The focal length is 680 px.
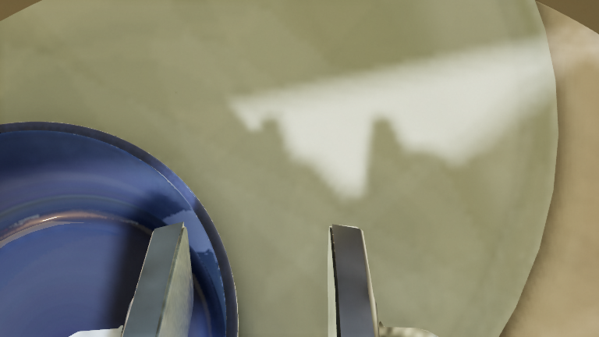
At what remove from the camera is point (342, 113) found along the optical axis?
0.238 metres

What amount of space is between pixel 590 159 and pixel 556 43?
0.048 metres

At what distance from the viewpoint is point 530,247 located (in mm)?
217

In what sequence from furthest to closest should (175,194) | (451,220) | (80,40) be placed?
(80,40) > (451,220) > (175,194)

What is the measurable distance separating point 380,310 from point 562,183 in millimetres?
80

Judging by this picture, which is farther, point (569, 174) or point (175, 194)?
point (569, 174)

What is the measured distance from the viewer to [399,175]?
0.230 metres

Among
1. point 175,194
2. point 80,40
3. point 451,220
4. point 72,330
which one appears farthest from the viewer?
point 80,40

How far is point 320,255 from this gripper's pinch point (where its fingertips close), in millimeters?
74

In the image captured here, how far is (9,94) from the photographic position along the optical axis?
0.240 m

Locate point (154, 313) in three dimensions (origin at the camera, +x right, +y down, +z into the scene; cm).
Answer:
(-2.5, 2.5, 11.8)

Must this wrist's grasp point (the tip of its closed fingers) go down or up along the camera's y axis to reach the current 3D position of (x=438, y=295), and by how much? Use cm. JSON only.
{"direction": "down", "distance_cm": 2.0}

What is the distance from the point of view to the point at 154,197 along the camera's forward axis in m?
0.195

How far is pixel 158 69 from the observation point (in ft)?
0.801

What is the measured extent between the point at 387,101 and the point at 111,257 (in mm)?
107

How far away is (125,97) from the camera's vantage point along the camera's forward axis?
0.240 m

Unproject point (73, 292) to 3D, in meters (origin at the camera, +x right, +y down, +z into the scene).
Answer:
(-0.069, 0.038, 0.207)

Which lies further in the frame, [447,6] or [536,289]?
[447,6]

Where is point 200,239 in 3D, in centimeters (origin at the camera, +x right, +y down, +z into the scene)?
(-2.7, 1.9, 18.4)

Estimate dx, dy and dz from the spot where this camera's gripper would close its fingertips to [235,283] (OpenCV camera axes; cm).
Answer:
(-1.2, 1.6, 6.8)

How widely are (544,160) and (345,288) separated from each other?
131mm

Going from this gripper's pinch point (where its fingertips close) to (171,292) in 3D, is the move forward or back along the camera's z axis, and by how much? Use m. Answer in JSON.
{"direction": "back", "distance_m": 0.021}

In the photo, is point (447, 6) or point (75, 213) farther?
point (447, 6)

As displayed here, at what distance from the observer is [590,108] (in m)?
0.246

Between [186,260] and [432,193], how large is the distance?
0.109m

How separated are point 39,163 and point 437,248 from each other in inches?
4.89

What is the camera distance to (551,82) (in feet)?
0.787
